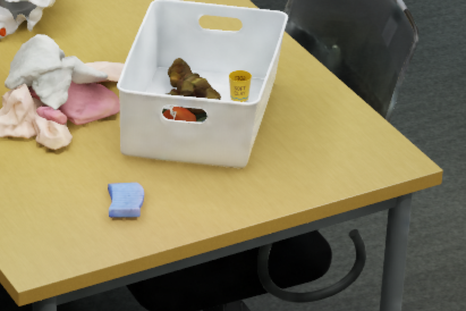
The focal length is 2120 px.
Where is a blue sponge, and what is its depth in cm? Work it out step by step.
Pixel: (121, 195)
Edge pixels: (111, 200), (143, 200)
Size in pixels = 143 - 111 = 32 px
Real size ≈ 6.1 cm
Depth = focal length × real size / size in pixels = 2120 × 6.1 / 32 = 404.1 cm
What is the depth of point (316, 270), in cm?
448.8
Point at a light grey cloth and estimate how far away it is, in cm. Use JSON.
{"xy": [43, 67], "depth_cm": 424.6}
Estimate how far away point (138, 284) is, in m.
4.423
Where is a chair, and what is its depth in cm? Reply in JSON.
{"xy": [229, 277], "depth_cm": 443.4}
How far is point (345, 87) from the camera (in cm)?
440.7
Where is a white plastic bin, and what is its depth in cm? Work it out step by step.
Pixel: (144, 86)
Edge pixels: (120, 74), (270, 91)
Size in pixels = √((270 - 120)² + (91 - 74)²) = 151 px
Real size ≈ 30.0 cm
Depth = focal length × real size / size in pixels = 2120 × 30.0 / 151 = 421.2 cm
